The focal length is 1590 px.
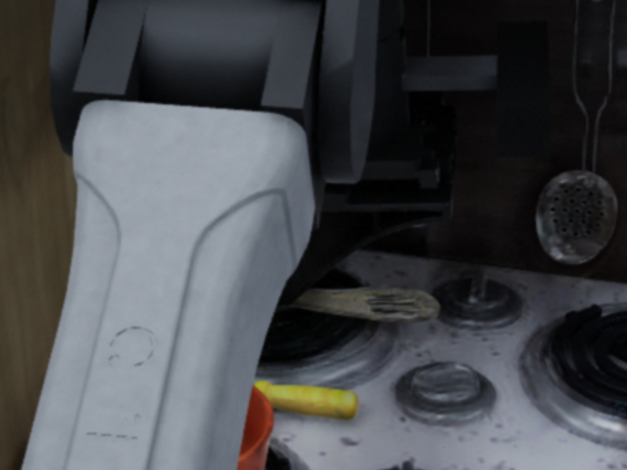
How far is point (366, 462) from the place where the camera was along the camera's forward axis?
0.763m

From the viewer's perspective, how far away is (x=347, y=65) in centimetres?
45.8

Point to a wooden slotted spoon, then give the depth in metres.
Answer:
(327, 298), 0.859 metres

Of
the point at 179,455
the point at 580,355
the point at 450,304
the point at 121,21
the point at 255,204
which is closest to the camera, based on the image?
the point at 179,455

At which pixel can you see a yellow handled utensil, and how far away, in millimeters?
(305,400), 789 millimeters

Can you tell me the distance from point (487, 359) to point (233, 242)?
17.20 inches

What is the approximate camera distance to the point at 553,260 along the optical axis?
92.6 cm

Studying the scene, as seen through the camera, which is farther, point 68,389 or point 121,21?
point 121,21

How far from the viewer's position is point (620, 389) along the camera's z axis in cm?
78.8

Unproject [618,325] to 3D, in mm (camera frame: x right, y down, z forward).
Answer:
(165, 49, 852)

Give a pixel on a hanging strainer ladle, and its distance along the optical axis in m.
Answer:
[567, 249], 0.902 m

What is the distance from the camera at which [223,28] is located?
1.525 ft

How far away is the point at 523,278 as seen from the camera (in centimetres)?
92.5

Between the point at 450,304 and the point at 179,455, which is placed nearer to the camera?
the point at 179,455

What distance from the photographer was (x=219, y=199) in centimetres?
43.4

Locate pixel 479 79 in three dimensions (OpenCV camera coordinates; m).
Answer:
(0.080, -0.075, 0.760)

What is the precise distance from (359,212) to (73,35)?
344 mm

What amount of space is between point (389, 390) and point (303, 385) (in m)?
0.050

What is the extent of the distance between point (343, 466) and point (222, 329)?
0.356 m

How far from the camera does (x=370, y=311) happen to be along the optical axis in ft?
2.782
